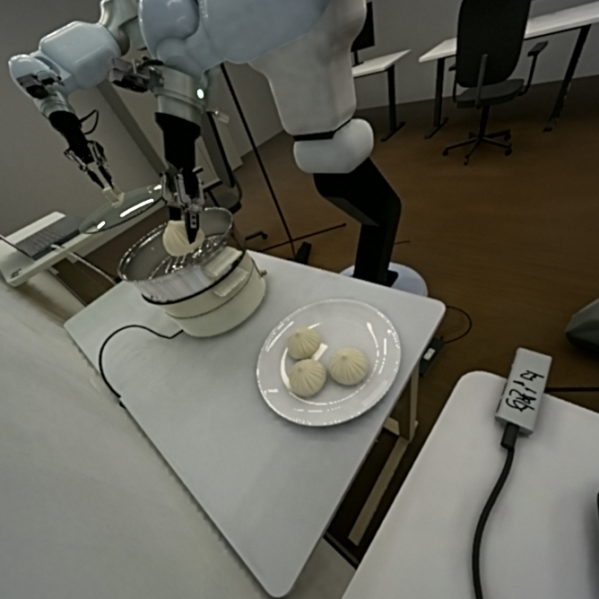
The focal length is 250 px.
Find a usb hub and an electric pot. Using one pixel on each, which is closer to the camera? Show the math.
Usb hub: at (524, 377), depth ≈ 24.1 cm
Electric pot: at (245, 302), depth ≈ 67.5 cm
Depths: 24.1 < 67.5
Answer: usb hub
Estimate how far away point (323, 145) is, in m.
0.780
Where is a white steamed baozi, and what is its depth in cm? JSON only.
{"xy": [177, 236], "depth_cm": 47.1}
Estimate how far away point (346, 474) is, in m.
0.411
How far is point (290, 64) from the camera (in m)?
0.649
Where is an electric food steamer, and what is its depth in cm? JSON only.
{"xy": [181, 306], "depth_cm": 60.0}
